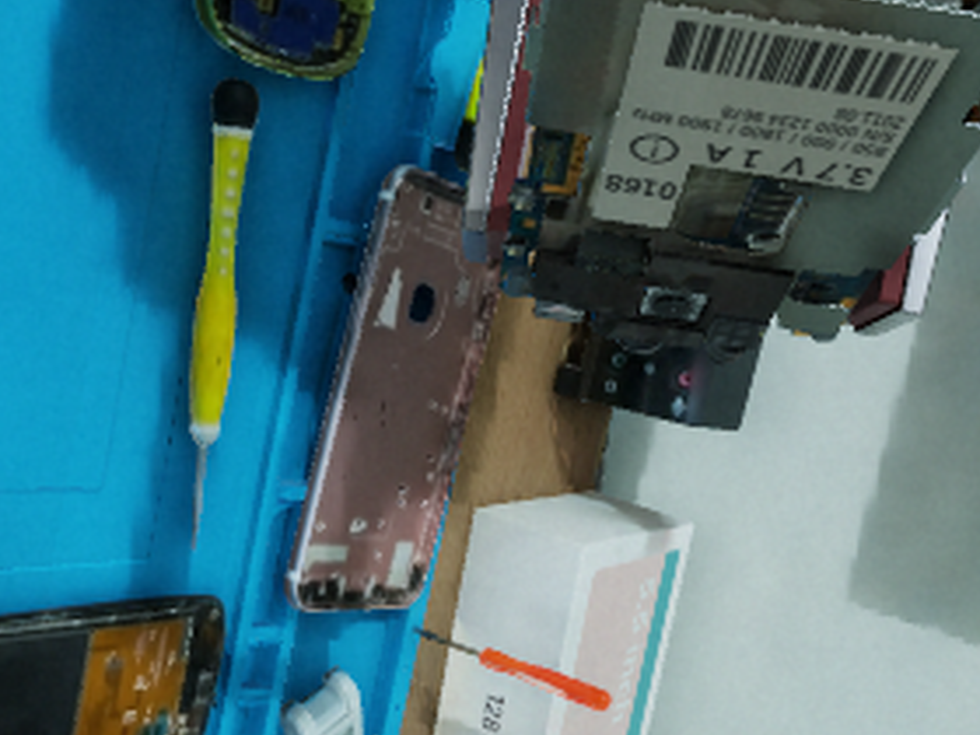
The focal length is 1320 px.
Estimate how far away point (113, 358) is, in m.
0.336
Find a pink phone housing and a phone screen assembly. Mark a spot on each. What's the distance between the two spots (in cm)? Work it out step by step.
Pink phone housing: pixel (418, 222), depth ≈ 40.2 cm
Phone screen assembly: pixel (78, 708), depth ≈ 35.2 cm
Gap in the image plane ≈ 16.6 cm
Depth gap = 40.2 - 35.2 = 5.0 cm
Distance = √(gap in the image plane² + depth gap²) = √(16.6² + 5.0²) = 17.3 cm
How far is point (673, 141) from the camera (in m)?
0.162
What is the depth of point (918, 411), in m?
0.522
